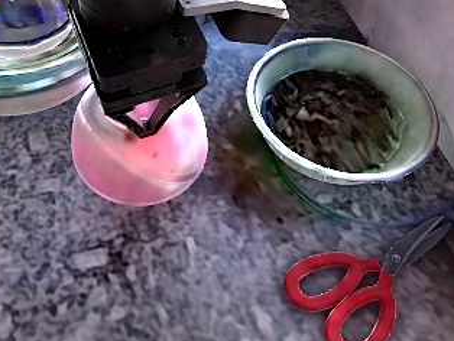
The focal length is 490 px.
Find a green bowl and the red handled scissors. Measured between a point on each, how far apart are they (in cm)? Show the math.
Green bowl: pixel (359, 62), depth ≈ 53.6 cm
Red handled scissors: pixel (401, 249), depth ≈ 44.7 cm
Difference in the image plane ≈ 19.2 cm
Depth difference = 53.6 - 44.7 = 8.9 cm
Distance = √(difference in the image plane² + depth difference²) = √(19.2² + 8.9²) = 21.2 cm
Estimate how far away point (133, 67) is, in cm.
26.8
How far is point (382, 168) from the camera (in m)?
0.490
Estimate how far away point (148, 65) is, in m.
0.269
